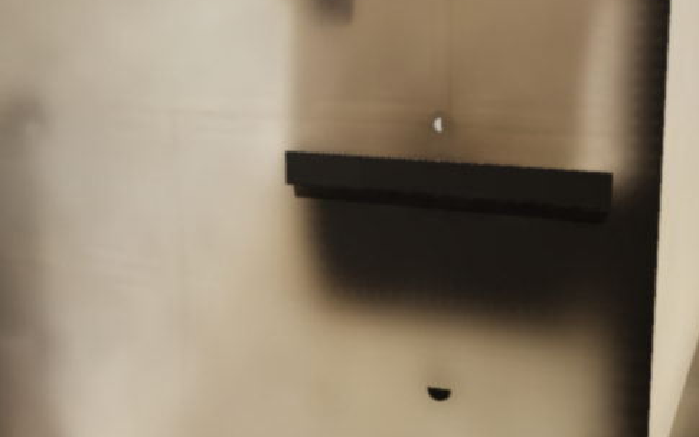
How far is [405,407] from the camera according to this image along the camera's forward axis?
5.799 ft

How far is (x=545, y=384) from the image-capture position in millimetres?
1654

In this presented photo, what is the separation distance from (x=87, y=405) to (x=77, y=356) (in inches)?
4.11

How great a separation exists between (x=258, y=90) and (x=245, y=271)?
33.4cm

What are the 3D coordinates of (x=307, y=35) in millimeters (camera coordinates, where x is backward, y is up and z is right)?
(-1723, 312, -71)

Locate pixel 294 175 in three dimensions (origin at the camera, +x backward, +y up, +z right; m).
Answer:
(-1.778, 0.076, -0.096)

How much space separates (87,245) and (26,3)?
1.594ft

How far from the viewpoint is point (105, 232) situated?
1.974 metres

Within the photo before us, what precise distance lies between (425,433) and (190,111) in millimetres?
714

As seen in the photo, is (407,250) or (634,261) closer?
(634,261)

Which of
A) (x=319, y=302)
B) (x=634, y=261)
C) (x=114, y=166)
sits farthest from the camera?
(x=114, y=166)

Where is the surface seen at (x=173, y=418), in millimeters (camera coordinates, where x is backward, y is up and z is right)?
(-1983, -394, -346)

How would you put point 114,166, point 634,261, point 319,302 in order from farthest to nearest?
point 114,166
point 319,302
point 634,261

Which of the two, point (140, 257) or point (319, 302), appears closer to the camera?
point (319, 302)

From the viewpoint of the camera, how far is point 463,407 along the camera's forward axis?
5.649 ft

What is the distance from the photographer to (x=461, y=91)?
1.628 m

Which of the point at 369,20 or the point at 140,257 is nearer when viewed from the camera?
the point at 369,20

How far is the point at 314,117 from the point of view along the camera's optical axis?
5.721 ft

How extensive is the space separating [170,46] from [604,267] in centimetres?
86.1

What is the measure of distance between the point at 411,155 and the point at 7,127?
869 mm

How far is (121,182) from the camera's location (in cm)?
193.7

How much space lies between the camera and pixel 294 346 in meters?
1.840

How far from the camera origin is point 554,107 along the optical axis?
5.156ft
